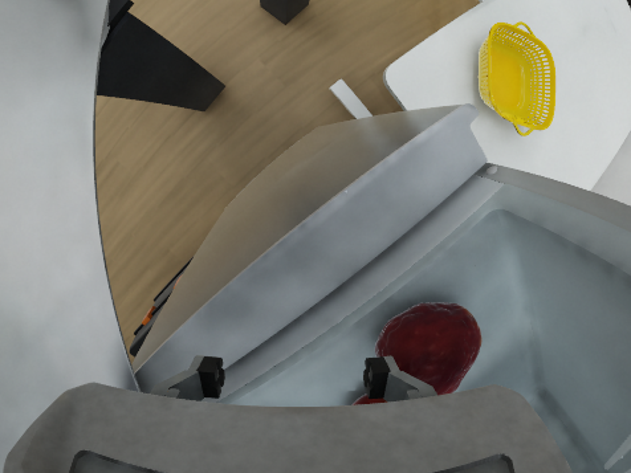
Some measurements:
What is the depth value of the yellow plastic basket seen at (504, 69) (inches)? Return JSON.
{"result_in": 18.3}

Is distance camera to pixel (329, 315) smaller than 20 inches? Return JSON.
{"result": true}

What distance is pixel (472, 15) from the camera at (inches)? Return JSON.
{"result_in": 16.5}

Give the depth of pixel (74, 163) relative to the camera. Answer in inches. Return JSON.
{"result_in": 5.8}

Depth estimate for pixel (316, 117), please. Answer in inches. Return JSON.
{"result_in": 45.7}

Let me know the depth of pixel (165, 249). Answer in inches. Return JSON.
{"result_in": 50.3}

Depth to pixel (395, 17), please. Answer in inches. Return JSON.
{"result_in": 40.5}

I'd like the distance from the camera to pixel (82, 0). Answer in inches. Return JSON.
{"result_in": 4.1}

